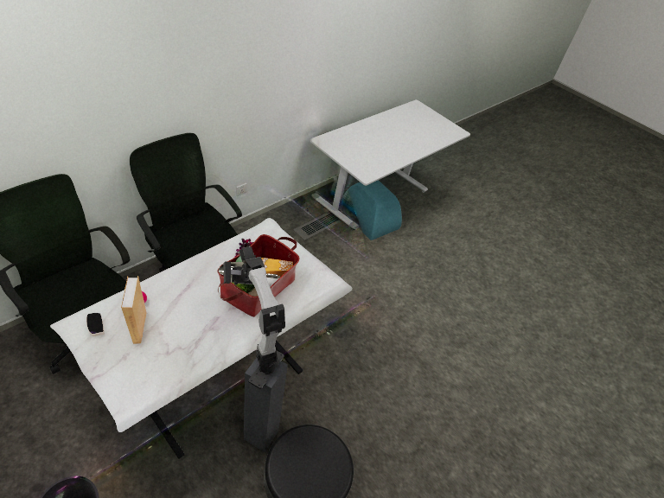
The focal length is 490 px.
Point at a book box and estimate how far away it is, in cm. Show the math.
Pixel: (137, 319)
Edges: (127, 279), (141, 341)
Size in pixels = sqrt((141 - 127)^2 + (341 - 279)^2) = 64 px
True size ≈ 29.5 cm
Depth = focal length * true size / size in pixels = 490 * 29.5 / 64 = 225.9 cm
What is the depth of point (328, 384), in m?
2.999
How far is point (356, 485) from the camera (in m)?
2.606
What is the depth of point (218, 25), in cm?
268.7
